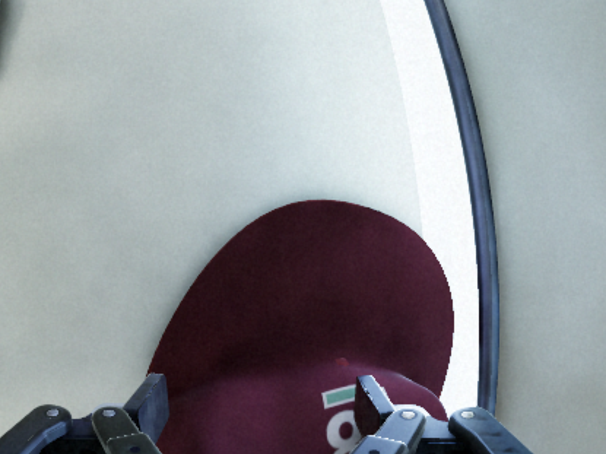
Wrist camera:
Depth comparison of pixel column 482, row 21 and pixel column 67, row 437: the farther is pixel column 482, row 21.
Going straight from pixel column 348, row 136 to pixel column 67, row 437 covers 185 millimetres.
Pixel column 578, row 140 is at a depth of 103 millimetres.
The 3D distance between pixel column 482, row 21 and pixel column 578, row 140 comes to 73 millimetres.
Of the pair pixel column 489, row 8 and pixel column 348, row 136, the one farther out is pixel column 348, row 136.
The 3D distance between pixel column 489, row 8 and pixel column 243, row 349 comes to 198 millimetres.
